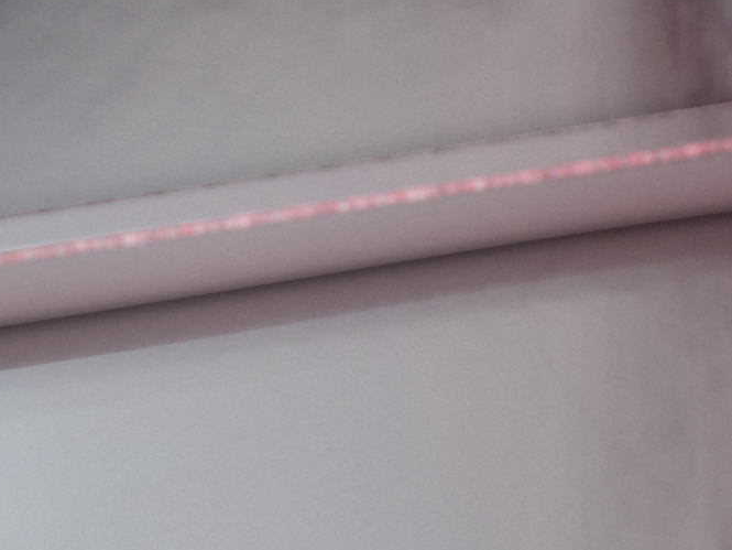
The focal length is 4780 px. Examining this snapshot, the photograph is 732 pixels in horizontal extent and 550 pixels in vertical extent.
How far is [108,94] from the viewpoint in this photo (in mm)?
1274

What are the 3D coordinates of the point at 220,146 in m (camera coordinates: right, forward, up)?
(-0.038, 1.259, 0.034)

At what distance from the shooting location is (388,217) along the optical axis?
1.216 meters

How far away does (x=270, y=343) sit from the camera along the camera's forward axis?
121.6cm

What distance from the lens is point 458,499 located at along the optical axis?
46.55 inches

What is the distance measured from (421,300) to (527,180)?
42 mm

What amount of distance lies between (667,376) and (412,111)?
110 millimetres

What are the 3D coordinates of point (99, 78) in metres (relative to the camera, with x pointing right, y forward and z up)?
(-0.071, 1.278, 0.052)

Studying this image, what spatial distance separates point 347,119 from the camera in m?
1.261

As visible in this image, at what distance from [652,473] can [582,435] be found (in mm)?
21

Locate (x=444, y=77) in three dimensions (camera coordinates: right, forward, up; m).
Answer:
(0.021, 1.267, 0.052)

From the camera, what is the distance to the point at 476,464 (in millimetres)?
1189

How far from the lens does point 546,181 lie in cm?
121.4

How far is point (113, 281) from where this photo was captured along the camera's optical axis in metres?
1.219

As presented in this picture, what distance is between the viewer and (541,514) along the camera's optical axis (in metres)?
1.178

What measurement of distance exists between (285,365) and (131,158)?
82mm
